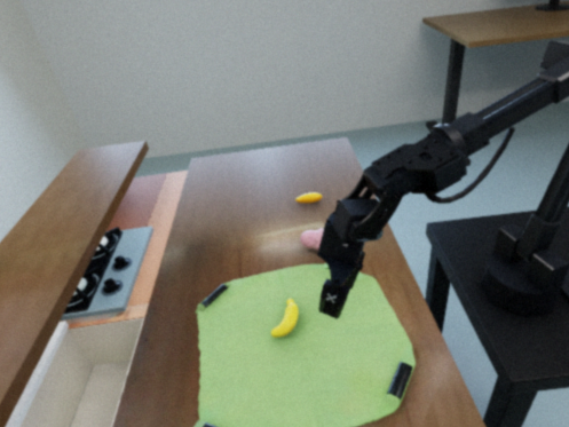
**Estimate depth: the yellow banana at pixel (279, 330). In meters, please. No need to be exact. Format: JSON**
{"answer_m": 0.58}

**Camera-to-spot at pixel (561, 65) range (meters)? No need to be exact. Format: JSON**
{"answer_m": 0.38}

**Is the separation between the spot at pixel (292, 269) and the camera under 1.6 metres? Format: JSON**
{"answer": true}

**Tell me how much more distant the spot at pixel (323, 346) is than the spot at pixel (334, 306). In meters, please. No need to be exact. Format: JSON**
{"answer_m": 0.11}

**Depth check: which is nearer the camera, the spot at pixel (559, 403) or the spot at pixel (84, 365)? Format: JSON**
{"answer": "spot at pixel (84, 365)"}

